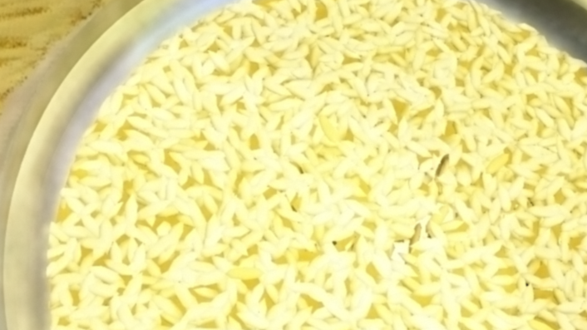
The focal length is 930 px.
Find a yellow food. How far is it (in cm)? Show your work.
Location: (465, 251)
Edges: (420, 239), (507, 326)
Size in pixels = sqrt((507 - 420)^2 + (326 - 239)^2) = 123 px
Physical size ≈ 2.5 cm
Distance from the camera = focal length * physical size / size in pixels = 930 * 2.5 / 123 = 18.9 cm
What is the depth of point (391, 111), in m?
0.206
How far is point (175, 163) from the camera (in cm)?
19.6
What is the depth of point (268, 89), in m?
0.204
